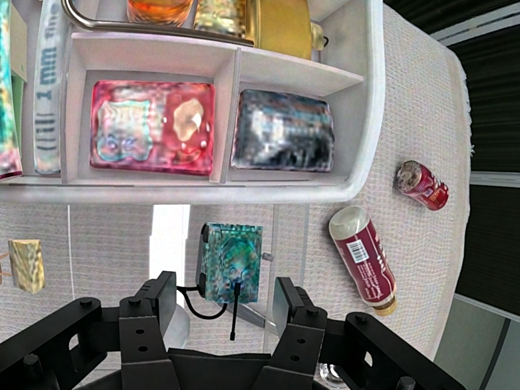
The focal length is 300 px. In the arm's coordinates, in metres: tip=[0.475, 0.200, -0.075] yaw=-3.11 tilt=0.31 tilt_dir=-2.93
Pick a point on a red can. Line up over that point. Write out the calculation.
Red can: at (433, 190)
Where the gripper would land: (213, 279)
Gap right in the image ≈ 0.352 m
Gap up in the image ≈ 0.068 m
Image right, in the arm's axes = (cos(yaw), sin(yaw)) = (cos(-3.11), sin(-3.11)) = (-1.000, -0.032)
Image up, in the arm's axes = (-sin(yaw), cos(yaw)) = (0.032, -1.000)
Move = gap right × image right + gap up × image up = 0.352 × (-1.000, -0.032) + 0.068 × (0.032, -1.000) = (-0.350, -0.079) m
Target = tip + move = (0.475, 0.200) + (-0.350, -0.079) = (0.125, 0.121) m
Length of the move = √((-0.350)² + (-0.079)²) = 0.359 m
Lined up to begin with (within 0.02 m)? 0.359 ≥ 0.02, so no
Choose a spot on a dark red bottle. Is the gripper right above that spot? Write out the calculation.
Dark red bottle: at (366, 243)
Where the gripper would land: (213, 279)
Gap right in the image ≈ 0.211 m
Gap up in the image ≈ -0.004 m
Image right, in the arm's axes = (cos(yaw), sin(yaw)) = (cos(-3.11), sin(-3.11)) = (-1.000, -0.032)
Image up, in the arm's axes = (-sin(yaw), cos(yaw)) = (0.032, -1.000)
Move = gap right × image right + gap up × image up = 0.211 × (-1.000, -0.032) + (-0.004) × (0.032, -1.000) = (-0.211, -0.003) m
Target = tip + move = (0.475, 0.200) + (-0.211, -0.003) = (0.264, 0.197) m
Length of the move = √((-0.211)² + (-0.003)²) = 0.211 m
Lined up (within 0.02 m)? 0.211 ≥ 0.02, so no
